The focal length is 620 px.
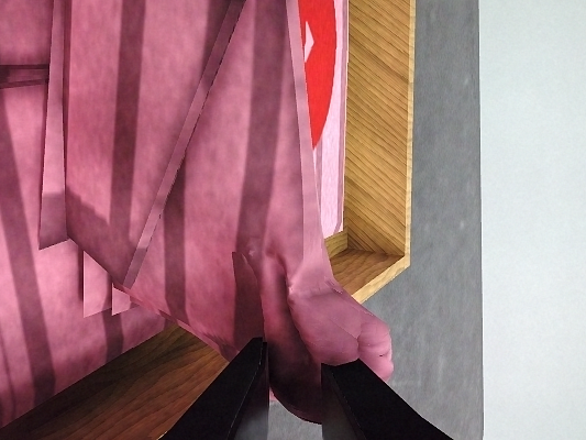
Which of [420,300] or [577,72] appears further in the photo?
[577,72]

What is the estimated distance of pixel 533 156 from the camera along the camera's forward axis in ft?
1.946

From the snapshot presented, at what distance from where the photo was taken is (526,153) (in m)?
0.595

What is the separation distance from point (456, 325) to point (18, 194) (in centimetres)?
51.0

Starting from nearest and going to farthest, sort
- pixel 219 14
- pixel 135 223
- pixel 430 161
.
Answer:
pixel 219 14
pixel 135 223
pixel 430 161

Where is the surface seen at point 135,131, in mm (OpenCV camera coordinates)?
(-36, -20, 143)

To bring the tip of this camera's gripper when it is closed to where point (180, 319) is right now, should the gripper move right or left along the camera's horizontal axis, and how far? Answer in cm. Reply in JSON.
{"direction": "left", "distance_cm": 2.9}

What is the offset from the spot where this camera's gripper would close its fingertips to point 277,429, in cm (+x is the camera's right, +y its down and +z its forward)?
(-0.8, 7.8, 18.8)

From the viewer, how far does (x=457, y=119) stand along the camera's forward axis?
53.4cm

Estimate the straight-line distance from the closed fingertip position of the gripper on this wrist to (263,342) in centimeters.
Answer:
0.9

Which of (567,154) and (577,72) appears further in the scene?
(567,154)

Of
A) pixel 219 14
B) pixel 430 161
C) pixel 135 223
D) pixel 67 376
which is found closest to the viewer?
pixel 219 14

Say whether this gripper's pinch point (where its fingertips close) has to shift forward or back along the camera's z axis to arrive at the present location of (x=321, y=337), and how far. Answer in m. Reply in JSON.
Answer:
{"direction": "back", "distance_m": 0.018}

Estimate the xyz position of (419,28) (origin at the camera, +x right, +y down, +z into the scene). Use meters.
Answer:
(0.088, -0.134, 0.430)

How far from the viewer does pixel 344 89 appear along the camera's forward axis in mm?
293

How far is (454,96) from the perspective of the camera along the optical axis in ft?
1.701

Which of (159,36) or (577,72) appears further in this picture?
(577,72)

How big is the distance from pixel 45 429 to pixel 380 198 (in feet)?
0.684

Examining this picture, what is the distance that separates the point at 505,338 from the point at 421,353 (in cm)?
23.2

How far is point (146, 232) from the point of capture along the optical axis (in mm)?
149

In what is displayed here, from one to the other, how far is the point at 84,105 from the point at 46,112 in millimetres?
17

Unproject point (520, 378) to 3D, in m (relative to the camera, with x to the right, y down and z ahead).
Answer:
(0.265, 0.185, 0.712)

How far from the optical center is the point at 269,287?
4.81 inches

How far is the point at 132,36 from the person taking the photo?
0.138m

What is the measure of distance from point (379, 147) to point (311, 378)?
9.05 inches

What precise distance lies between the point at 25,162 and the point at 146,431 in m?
0.082

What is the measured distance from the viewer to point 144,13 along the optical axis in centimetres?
13.4
